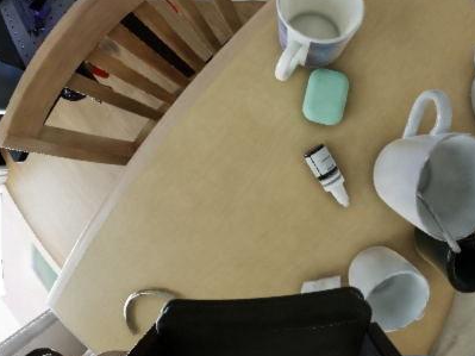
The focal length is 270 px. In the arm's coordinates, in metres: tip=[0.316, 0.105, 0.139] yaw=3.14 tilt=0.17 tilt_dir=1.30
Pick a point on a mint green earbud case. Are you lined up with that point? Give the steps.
Mint green earbud case: pixel (324, 108)
Where the gripper would land: (277, 216)
Gap right in the picture ≈ 0.050 m
Gap up in the picture ≈ 0.121 m
Picture right, in the arm's axes = (cos(yaw), sin(yaw)) = (cos(3.14), sin(3.14)) = (-1.000, 0.002)
Picture up, in the arm's axes = (-sin(yaw), cos(yaw)) = (-0.002, -1.000)
Move = gap right × picture right + gap up × picture up = 0.050 × (-1.000, 0.002) + 0.121 × (-0.002, -1.000) = (-0.050, -0.121) m
Goal = tip + move = (0.316, 0.105) + (-0.050, -0.121) = (0.266, -0.016) m
Distance to move = √((-0.050)² + (-0.121)²) = 0.131 m
Lined up (within 0.02 m)? 0.131 ≥ 0.02, so no
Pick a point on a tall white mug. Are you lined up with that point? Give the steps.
Tall white mug: pixel (456, 180)
Where the gripper would land: (277, 216)
Gap right in the picture ≈ 0.189 m
Gap up in the picture ≈ 0.046 m
Picture right, in the arm's axes = (cos(yaw), sin(yaw)) = (cos(3.14), sin(3.14)) = (-1.000, 0.002)
Picture up, in the arm's axes = (-sin(yaw), cos(yaw)) = (-0.002, -1.000)
Move = gap right × picture right + gap up × picture up = 0.189 × (-1.000, 0.002) + 0.046 × (-0.002, -1.000) = (-0.189, -0.046) m
Goal = tip + move = (0.316, 0.105) + (-0.189, -0.046) = (0.127, 0.059) m
Distance to move = √((-0.189)² + (-0.046)²) = 0.195 m
Lined up (within 0.02 m)? 0.195 ≥ 0.02, so no
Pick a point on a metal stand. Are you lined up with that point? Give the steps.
Metal stand: pixel (129, 320)
Where the gripper would land: (277, 216)
Gap right in the picture ≈ -0.223 m
Gap up in the picture ≈ -0.182 m
Picture right, in the arm's axes = (cos(yaw), sin(yaw)) = (cos(3.14), sin(3.14)) = (-1.000, 0.002)
Picture up, in the arm's axes = (-sin(yaw), cos(yaw)) = (-0.002, -1.000)
Move = gap right × picture right + gap up × picture up = -0.223 × (-1.000, 0.002) + (-0.182) × (-0.002, -1.000) = (0.223, 0.182) m
Goal = tip + move = (0.316, 0.105) + (0.223, 0.182) = (0.539, 0.287) m
Distance to move = √(0.223² + 0.182²) = 0.288 m
Lined up (within 0.02 m)? 0.288 ≥ 0.02, so no
